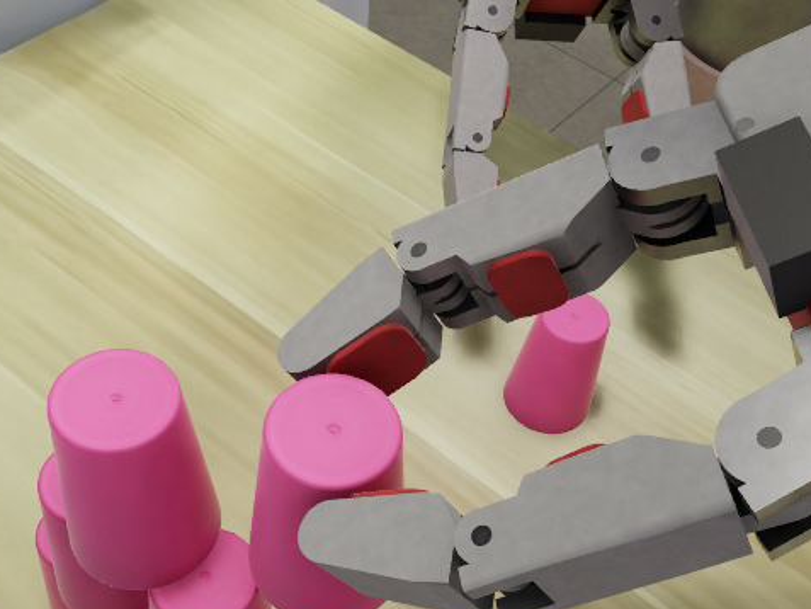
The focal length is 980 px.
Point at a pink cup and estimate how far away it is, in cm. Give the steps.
Position in the image: (145, 489)
Opposite edges: (59, 483), (203, 454)
Size in pixels = √((203 − 59)² + (483 − 454)²) = 147 px
True size ≈ 5.0 cm
Distance = focal length × true size / size in pixels = 980 × 5.0 / 147 = 33.3 cm
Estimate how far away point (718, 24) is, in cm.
71.7
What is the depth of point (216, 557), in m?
0.39
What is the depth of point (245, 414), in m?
0.63
